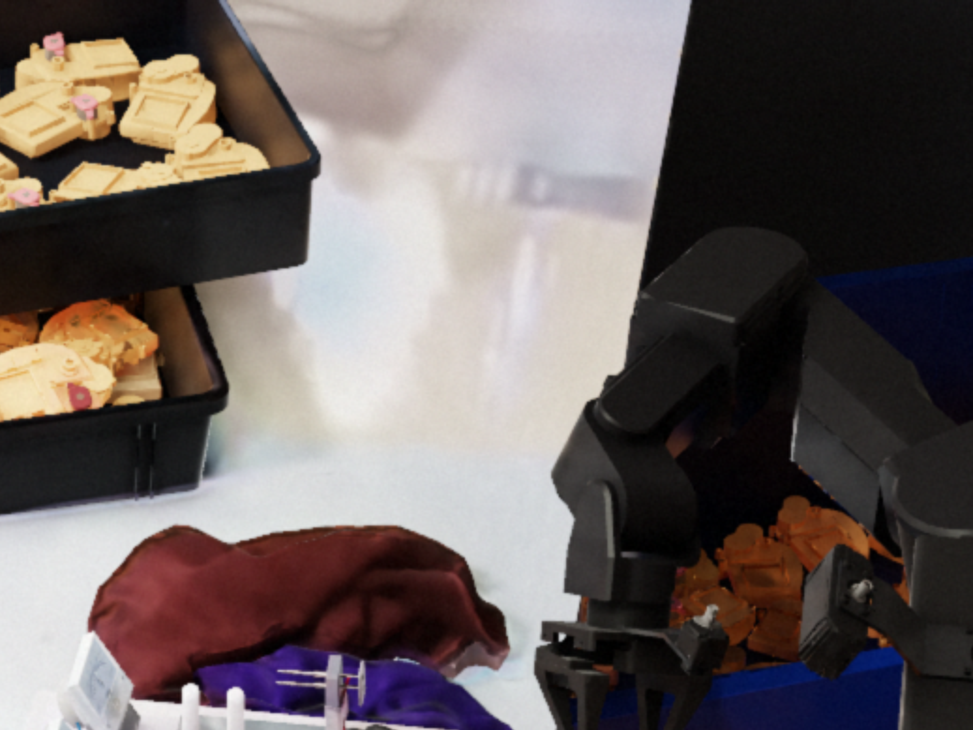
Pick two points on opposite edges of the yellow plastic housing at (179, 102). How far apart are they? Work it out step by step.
Real size ≈ 7.4 cm
Edge pixels: (129, 102), (215, 102)
Size in the image = 215 - 129 = 86 px
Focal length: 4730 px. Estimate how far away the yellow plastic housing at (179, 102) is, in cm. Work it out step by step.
Distance from the camera = focal length × real size / size in the image = 4730 × 7.4 / 86 = 407.0 cm
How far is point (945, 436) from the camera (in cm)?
319.9
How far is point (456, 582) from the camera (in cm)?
358.5
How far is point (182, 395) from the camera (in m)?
3.81
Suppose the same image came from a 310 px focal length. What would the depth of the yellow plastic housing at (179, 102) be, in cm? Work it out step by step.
Distance from the camera = focal length × real size / size in the image = 310 × 7.4 / 86 = 26.7 cm
